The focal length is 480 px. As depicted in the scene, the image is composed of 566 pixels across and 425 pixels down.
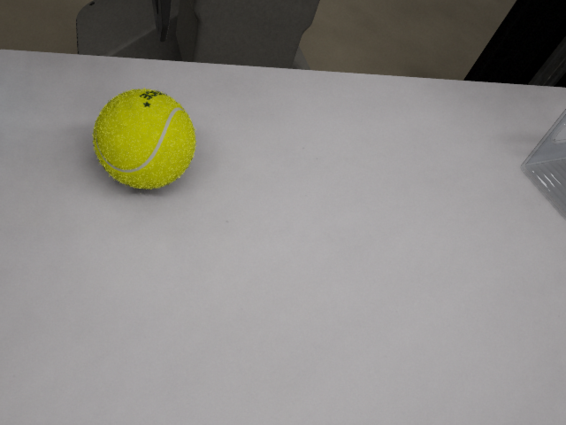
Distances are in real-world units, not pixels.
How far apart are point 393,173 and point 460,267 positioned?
101mm

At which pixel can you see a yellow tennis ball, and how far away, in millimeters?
(144, 122), 296 millimeters

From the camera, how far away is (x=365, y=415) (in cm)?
28.2

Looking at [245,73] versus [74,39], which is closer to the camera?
[245,73]

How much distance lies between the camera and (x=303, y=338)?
11.91 inches

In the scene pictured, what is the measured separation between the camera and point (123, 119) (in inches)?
11.66

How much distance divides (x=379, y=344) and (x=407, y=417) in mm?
46

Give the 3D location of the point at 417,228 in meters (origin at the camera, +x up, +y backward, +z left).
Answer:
(-0.013, -0.392, -0.109)

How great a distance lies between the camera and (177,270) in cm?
30.9

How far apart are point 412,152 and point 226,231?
21.0 cm

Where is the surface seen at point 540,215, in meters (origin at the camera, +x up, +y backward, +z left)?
(-0.003, -0.448, -0.238)

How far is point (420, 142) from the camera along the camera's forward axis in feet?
1.540

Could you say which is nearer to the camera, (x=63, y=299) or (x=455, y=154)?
(x=63, y=299)

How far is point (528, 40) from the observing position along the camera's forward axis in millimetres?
1631

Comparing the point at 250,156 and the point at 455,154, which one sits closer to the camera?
the point at 250,156

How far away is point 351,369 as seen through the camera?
298mm

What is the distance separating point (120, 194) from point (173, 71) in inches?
6.01

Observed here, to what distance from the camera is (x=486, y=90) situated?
0.571m
